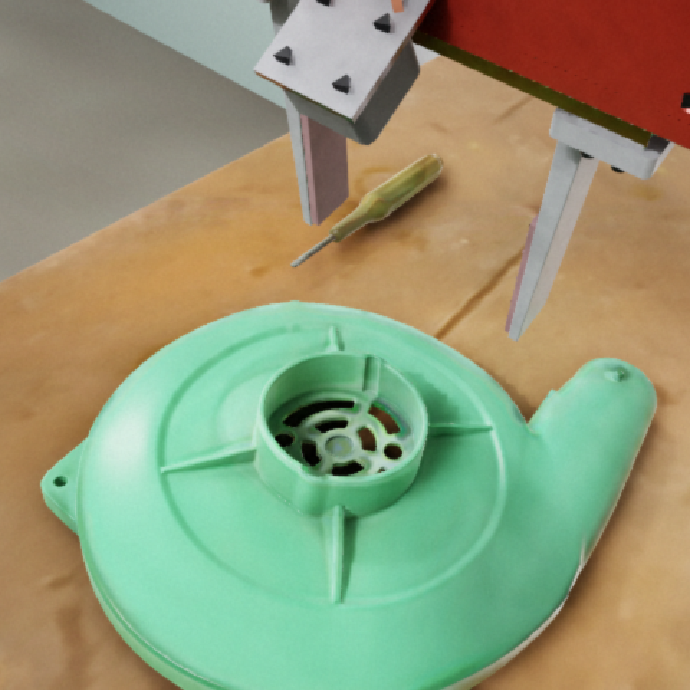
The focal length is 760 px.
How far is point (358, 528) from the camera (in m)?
0.256
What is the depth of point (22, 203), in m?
1.550
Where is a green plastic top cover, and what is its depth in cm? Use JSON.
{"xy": [258, 546], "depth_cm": 24.4}
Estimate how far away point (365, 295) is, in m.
0.372
